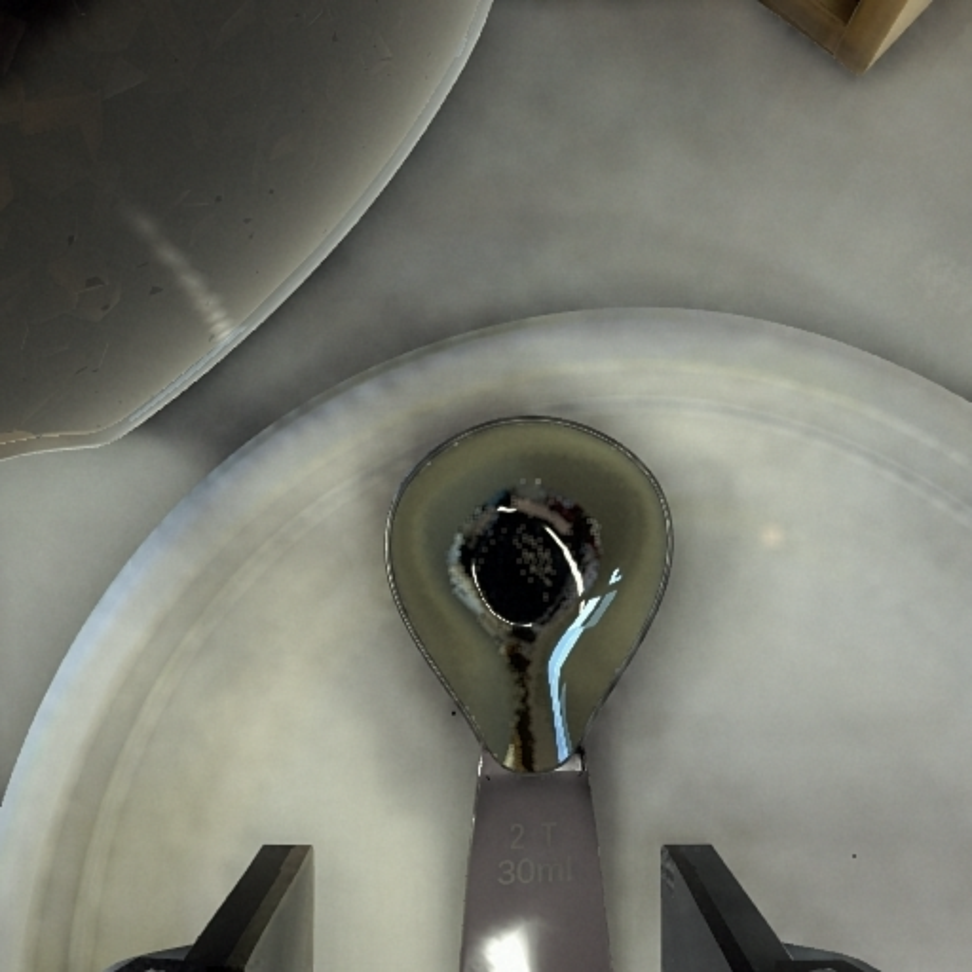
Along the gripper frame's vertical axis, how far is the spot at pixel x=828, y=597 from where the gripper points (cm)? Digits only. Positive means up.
4.2
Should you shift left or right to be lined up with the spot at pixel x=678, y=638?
right
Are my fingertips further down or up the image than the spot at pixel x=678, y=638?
down
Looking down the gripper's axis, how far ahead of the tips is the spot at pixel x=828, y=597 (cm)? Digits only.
3.7
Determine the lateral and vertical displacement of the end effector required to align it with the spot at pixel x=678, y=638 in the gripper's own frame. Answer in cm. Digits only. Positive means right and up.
[3.7, 3.4]
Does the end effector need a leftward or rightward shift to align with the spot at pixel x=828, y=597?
right
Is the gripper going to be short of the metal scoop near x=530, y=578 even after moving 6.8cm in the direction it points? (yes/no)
no
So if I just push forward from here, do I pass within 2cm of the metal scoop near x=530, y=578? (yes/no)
no
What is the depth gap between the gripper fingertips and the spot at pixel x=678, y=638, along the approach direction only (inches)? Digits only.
1.4
